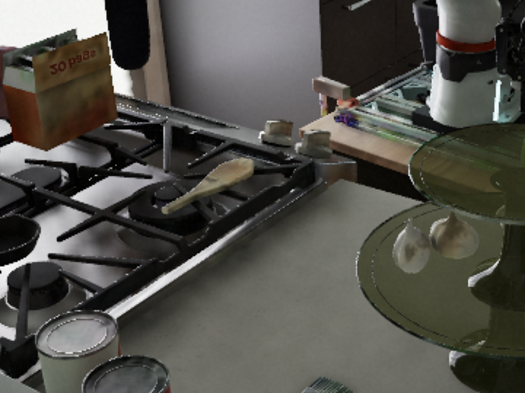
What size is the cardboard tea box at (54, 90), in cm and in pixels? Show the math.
Real size ≈ 15.4 cm
Opposite edges: (5, 100), (111, 79)
Size in the image = √((111 − 5)² + (100 − 79)²) = 108 px
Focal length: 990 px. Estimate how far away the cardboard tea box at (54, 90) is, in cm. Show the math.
Distance = focal length × real size ÷ size in the image = 990 × 15.4 ÷ 108 = 141.2 cm
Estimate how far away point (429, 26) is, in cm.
201.8
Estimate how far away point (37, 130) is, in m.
1.399
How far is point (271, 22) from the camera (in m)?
2.875
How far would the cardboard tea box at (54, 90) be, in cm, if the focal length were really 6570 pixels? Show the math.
Distance = focal length × real size ÷ size in the image = 6570 × 15.4 ÷ 108 = 936.8 cm
